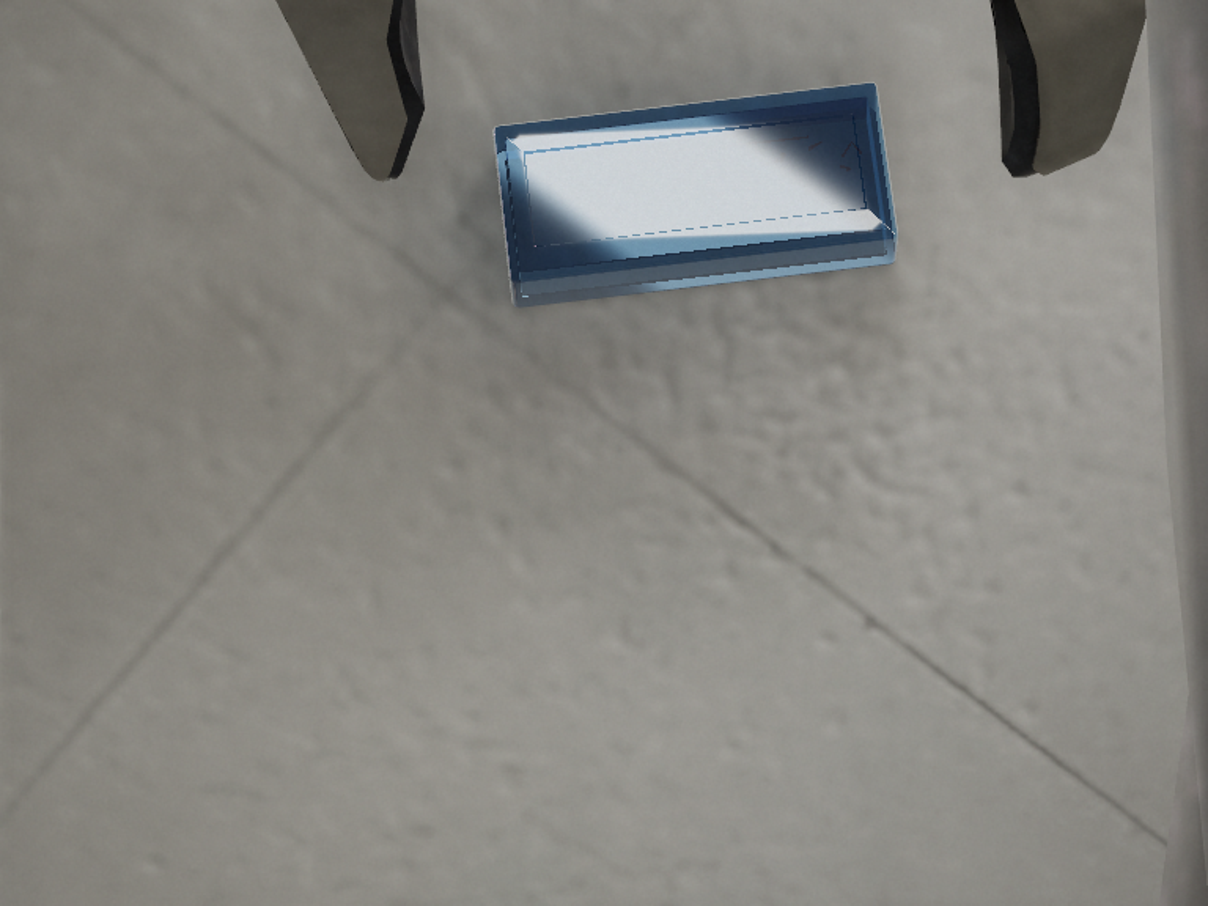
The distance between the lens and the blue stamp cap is 0.494 metres.
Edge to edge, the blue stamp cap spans 0.023 metres.
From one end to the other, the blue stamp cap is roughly 0.049 metres.
